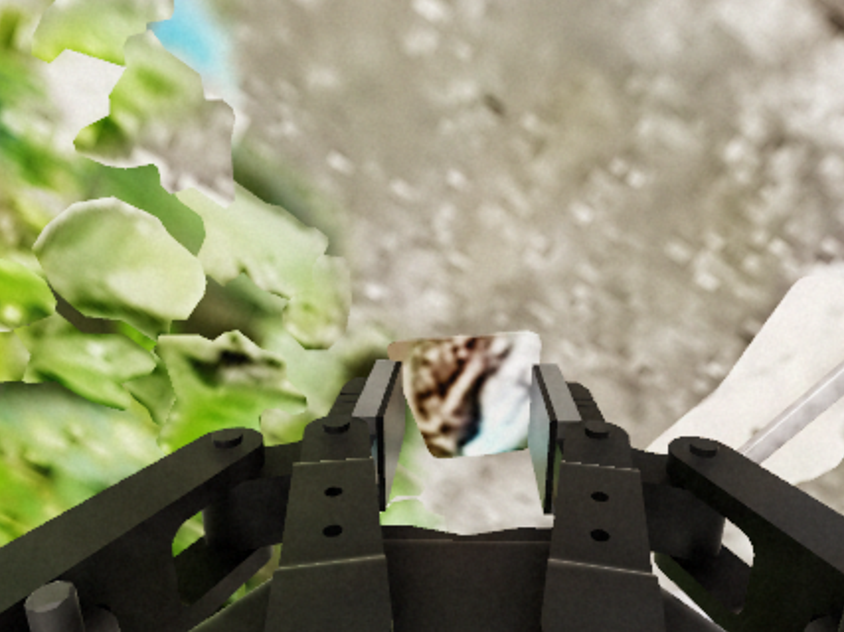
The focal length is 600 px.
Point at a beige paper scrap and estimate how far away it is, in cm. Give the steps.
Position in the image: (799, 330)
Edge pixels: (755, 337), (802, 393)
Apparent size = sqrt((802 - 755)^2 + (393 - 337)^2) = 73 px
True size: about 2.4 cm
Distance from the camera = focal length * true size / apparent size = 600 * 2.4 / 73 = 19.7 cm
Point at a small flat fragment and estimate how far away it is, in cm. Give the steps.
Position in the image: (447, 407)
Edge pixels: (407, 399), (529, 391)
Apparent size = sqrt((529 - 407)^2 + (399 - 391)^2) = 122 px
True size: about 3.2 cm
Distance from the camera = focal length * true size / apparent size = 600 * 3.2 / 122 = 15.7 cm
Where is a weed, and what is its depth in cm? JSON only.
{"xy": [143, 277], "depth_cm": 15.2}
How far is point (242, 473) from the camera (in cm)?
10.2
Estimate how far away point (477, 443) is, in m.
0.158
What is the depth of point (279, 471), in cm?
10.8
